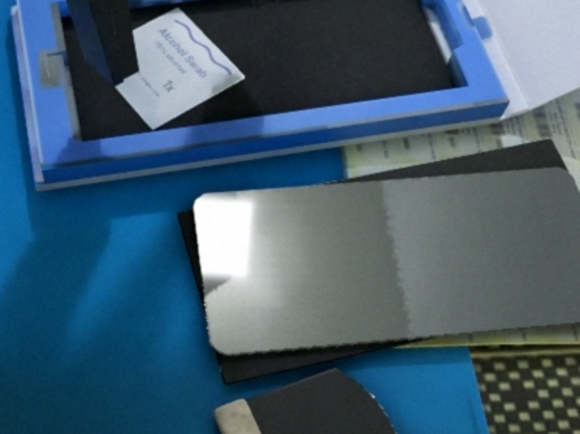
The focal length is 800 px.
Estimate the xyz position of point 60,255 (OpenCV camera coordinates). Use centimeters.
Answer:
(-9.4, 1.6, 32.1)

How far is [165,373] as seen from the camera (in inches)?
11.84

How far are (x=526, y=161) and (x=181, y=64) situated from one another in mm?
159

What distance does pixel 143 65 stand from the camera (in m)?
0.369

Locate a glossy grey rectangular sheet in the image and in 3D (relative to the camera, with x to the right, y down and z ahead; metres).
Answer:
(373, 229), at (0.034, 0.006, 0.340)

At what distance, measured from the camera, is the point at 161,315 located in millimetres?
314

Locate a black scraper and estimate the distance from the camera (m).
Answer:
(337, 433), 0.293 m

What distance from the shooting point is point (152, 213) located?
338 millimetres

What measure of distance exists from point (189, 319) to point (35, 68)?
13.2cm

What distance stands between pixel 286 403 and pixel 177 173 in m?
0.114

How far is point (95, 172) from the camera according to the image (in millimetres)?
334

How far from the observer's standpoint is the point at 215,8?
0.396 metres

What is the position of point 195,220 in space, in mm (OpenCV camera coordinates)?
(-40, 2, 333)

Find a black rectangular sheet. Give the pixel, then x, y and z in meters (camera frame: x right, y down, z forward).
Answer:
(470, 163), at (0.078, -0.022, 0.368)

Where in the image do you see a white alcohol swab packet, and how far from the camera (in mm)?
[167, 87], 364 mm

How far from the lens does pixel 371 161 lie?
366 millimetres

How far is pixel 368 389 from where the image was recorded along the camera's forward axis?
31.0 cm
